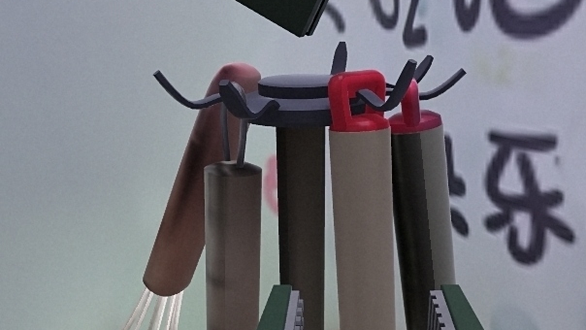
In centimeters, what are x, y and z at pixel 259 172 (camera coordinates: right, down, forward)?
(-1.1, 0.3, 19.5)

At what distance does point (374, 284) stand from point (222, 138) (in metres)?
0.07

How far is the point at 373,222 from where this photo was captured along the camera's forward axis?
18.4cm

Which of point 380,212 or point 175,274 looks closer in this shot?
point 380,212

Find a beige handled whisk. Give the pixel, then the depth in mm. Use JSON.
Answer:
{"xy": [372, 234], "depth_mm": 185}

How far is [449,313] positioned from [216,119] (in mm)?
114

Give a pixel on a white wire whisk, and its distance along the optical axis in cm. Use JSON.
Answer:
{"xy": [176, 232], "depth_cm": 22.6}

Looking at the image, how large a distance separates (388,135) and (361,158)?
13 millimetres

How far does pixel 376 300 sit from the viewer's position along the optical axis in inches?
7.47

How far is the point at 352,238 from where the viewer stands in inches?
7.34

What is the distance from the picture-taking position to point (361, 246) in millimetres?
186

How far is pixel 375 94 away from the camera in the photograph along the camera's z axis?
0.623ft

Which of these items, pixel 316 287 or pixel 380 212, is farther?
pixel 316 287

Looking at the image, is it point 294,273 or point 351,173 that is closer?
point 351,173

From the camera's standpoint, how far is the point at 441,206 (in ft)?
0.67

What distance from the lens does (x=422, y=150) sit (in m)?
0.20

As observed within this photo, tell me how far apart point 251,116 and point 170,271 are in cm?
9.5

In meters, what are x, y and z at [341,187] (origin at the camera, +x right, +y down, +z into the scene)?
(0.016, 0.008, 0.185)

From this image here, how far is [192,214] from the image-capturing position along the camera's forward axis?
0.22m
